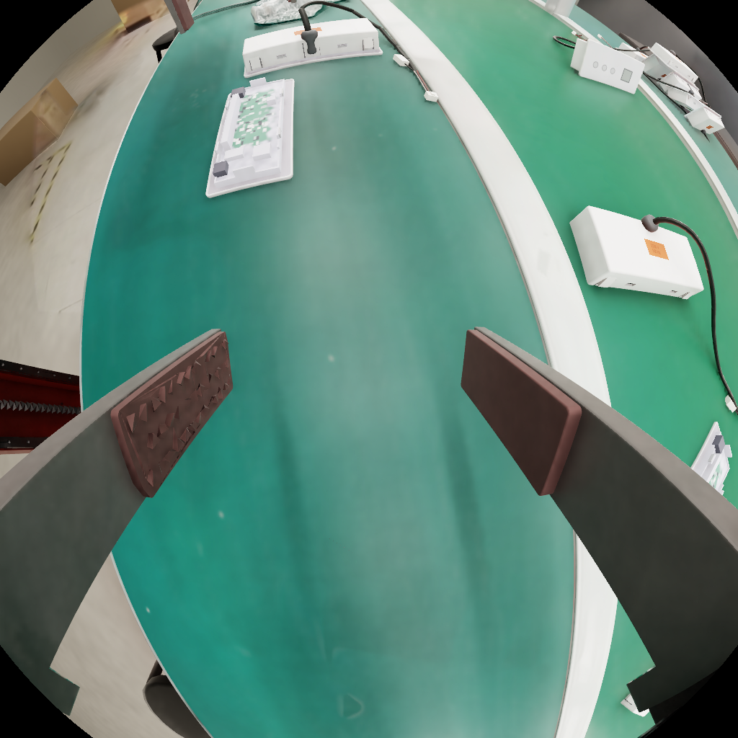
To be in line with the cable @ (673, 222), the fingertips should slide 22.4 cm right.
The left-right offset of the white housing @ (605, 257) with respect to the end effector is 15.7 cm right.
With respect to the fingers, the spot at (223, 296) is located on the left.
Only counting the approach direction, the spot at (465, 173) is forward of the fingertip plane by 11.9 cm.
Distance from the claw tips to the spot at (332, 500) is estimated at 8.8 cm.
